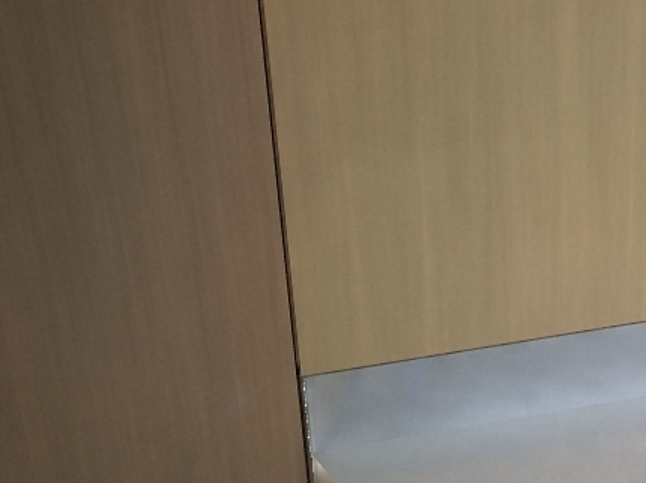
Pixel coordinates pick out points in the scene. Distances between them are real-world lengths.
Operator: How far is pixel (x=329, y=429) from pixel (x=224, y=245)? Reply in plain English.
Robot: The straight-line distance between pixel (x=329, y=429) and pixel (x=224, y=245) is 0.178 m.
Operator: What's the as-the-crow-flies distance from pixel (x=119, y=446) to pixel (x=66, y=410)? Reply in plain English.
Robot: The direct distance between pixel (x=119, y=446) and pixel (x=66, y=410) works out to 0.050 m.
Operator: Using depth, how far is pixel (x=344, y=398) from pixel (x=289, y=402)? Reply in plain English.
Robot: The estimated distance from pixel (x=289, y=402) to pixel (x=344, y=398) is 0.042 m.
